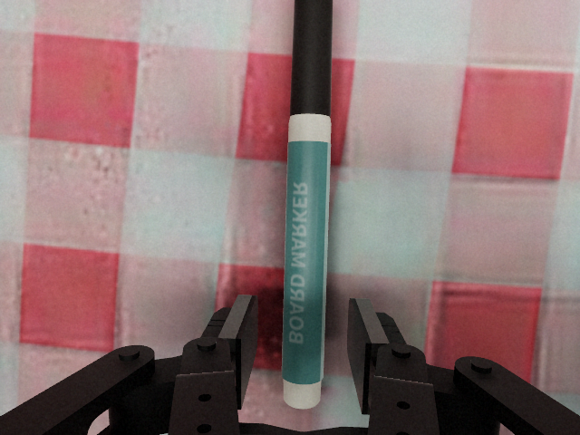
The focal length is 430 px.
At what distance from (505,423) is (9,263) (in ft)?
0.581

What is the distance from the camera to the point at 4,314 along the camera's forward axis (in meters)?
0.171

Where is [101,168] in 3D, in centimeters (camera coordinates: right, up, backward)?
(-7.3, 1.9, -16.7)

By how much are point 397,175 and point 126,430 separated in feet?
0.398

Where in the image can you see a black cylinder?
(309, 23)

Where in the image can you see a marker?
[299,340]

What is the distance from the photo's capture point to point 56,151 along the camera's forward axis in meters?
0.167

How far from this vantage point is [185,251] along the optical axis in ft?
0.551

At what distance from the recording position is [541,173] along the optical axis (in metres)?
0.163

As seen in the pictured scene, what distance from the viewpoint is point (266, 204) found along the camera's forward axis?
0.166 m

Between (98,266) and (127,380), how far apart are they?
0.082 meters

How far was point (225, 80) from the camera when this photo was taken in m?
0.164

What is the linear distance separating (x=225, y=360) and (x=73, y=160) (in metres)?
0.108

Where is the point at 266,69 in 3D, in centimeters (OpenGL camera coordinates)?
(-0.9, 5.6, -16.3)

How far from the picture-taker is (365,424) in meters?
0.169

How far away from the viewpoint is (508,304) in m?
0.166
